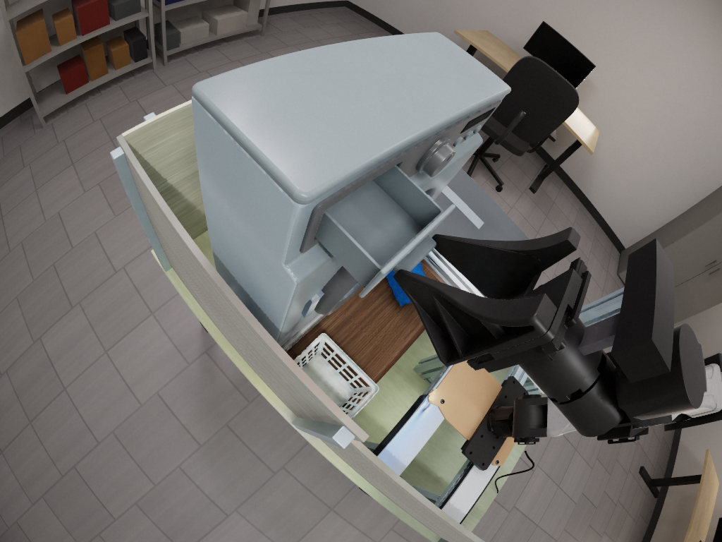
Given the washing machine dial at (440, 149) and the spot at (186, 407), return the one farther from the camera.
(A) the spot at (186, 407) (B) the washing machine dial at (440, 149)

(A) the spot at (186, 407)

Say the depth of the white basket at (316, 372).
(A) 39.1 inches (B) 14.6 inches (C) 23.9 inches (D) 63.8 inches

(C) 23.9 inches

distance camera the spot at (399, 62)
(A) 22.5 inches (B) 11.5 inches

(B) 11.5 inches

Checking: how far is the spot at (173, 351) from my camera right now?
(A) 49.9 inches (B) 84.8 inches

(A) 49.9 inches

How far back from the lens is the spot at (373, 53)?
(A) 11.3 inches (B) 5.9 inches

(A) 11.3 inches

